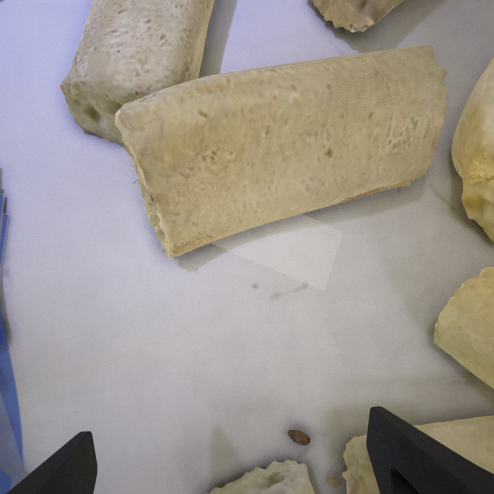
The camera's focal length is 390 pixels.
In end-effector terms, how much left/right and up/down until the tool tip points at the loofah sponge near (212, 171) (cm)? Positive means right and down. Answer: -0.5, -5.8
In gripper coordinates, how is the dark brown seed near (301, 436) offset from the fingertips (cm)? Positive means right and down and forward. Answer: 3.8, 7.6, 7.4
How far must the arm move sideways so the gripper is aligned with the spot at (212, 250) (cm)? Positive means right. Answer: -0.6
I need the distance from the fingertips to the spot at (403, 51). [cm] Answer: 17.6
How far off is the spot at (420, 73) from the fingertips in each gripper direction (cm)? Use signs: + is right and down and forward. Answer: 9.1, -10.2, 10.3
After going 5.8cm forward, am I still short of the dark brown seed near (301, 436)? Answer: yes
